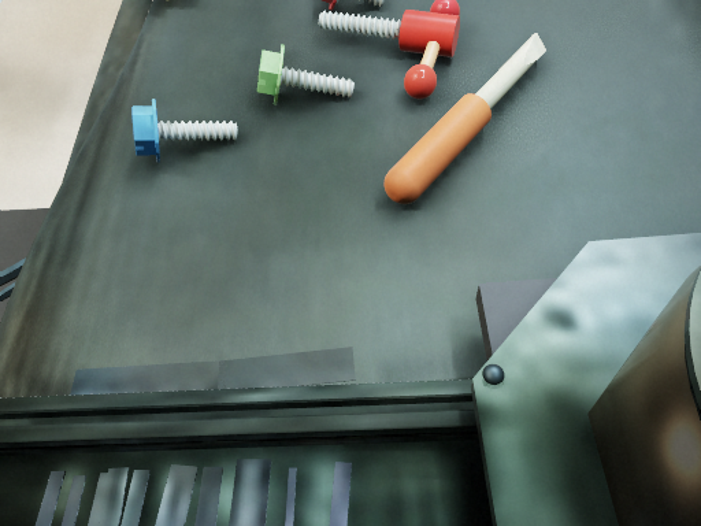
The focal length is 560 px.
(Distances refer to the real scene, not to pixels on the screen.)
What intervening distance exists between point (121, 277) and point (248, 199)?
0.08 metres

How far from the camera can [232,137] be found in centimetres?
34.0

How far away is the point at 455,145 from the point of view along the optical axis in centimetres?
30.4

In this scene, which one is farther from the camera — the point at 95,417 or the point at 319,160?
the point at 319,160

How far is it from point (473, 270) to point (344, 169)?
97 mm

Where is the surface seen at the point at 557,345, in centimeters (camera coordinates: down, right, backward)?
(3.2, 8.1, -22.0)

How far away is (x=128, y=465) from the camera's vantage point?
24.1cm

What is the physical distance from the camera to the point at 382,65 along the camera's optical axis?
1.220 ft

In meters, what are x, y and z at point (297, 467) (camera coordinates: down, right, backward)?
(0.086, -0.022, -0.235)

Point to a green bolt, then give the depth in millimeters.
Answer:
(273, 66), 333 millimeters

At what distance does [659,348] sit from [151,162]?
11.37 inches

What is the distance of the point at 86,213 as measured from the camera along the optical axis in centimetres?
32.0

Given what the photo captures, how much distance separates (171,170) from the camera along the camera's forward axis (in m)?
0.33

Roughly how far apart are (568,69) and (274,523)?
0.31m

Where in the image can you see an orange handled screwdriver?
[453, 129]

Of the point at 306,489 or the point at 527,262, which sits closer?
the point at 306,489

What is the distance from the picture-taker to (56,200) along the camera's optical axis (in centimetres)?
32.7

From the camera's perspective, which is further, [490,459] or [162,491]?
[162,491]

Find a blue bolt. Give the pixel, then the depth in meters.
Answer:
(149, 139), 0.315 meters

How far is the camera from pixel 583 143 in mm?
320
